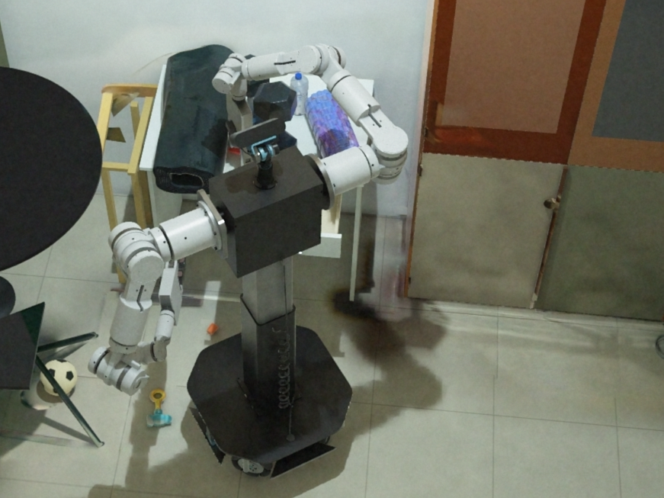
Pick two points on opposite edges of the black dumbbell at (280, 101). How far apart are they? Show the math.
Actual size ~ 15.0 cm
Endpoints: (253, 101), (297, 101)
Apparent size = 297 - 253 = 44 px
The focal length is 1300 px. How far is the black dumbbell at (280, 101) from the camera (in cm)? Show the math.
Depth = focal length * actual size / apparent size = 1300 * 15.0 / 44 = 443.2 cm
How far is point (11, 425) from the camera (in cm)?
481.0
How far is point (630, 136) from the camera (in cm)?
429.3
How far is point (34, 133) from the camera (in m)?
4.641
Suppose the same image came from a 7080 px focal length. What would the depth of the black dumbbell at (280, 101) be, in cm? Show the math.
Depth = focal length * actual size / apparent size = 7080 * 15.0 / 44 = 2413.6 cm
